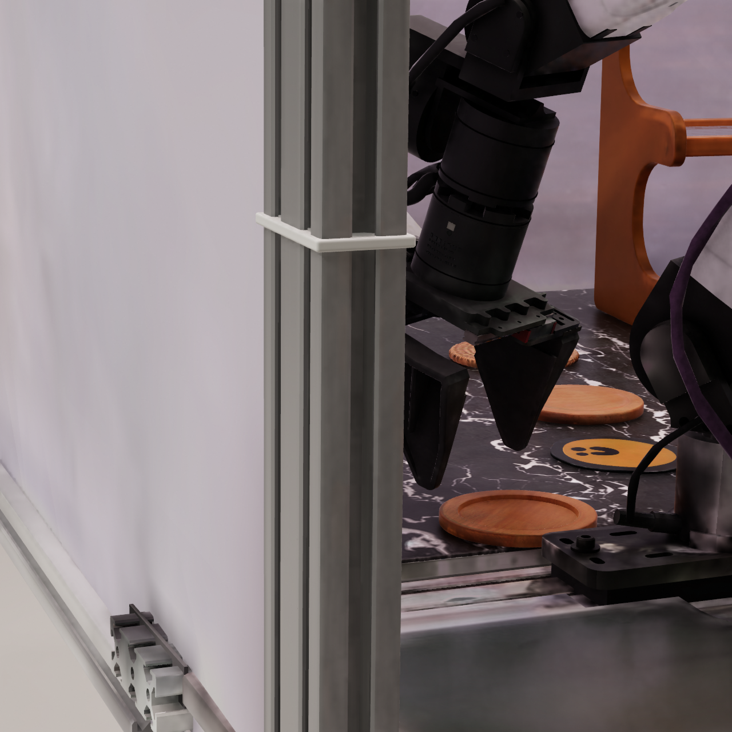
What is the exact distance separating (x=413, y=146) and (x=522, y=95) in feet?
0.262

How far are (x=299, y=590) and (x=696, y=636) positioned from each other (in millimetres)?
359

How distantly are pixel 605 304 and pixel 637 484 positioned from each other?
722mm

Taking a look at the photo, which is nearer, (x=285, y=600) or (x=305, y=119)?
(x=305, y=119)

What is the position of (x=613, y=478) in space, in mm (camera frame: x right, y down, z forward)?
(153, 70, 1272)

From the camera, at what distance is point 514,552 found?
113.4 centimetres

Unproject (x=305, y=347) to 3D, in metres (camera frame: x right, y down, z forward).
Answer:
(-0.020, -0.006, 0.678)

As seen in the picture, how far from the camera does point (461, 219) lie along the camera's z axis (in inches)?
44.91

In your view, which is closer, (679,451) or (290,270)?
(290,270)

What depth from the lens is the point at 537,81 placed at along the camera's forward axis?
3.693ft

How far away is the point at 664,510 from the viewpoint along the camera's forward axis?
120.6 cm

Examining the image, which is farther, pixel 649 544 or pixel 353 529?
pixel 649 544

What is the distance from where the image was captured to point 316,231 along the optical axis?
2.148 feet

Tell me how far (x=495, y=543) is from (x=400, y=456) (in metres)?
0.465

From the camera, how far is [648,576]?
41.44 inches

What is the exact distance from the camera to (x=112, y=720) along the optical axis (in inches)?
111.87

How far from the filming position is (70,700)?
2.911 meters
